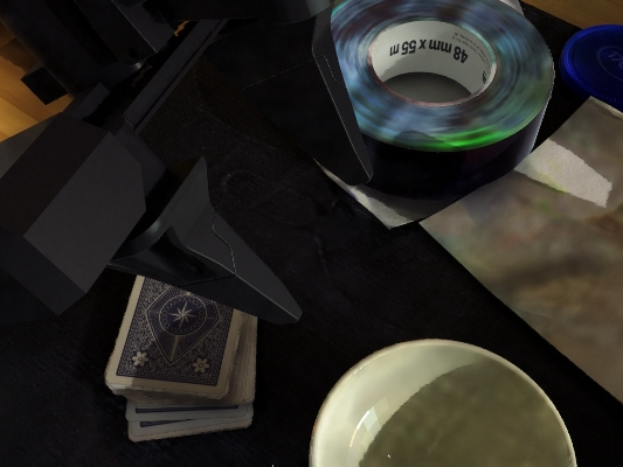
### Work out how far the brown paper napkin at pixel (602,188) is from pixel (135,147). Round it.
15 inches

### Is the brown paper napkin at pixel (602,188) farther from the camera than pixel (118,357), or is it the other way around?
the brown paper napkin at pixel (602,188)

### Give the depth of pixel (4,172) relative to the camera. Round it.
7 inches

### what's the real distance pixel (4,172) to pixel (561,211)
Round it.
15 inches

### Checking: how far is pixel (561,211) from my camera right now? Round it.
20 inches

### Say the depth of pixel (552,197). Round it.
20 inches

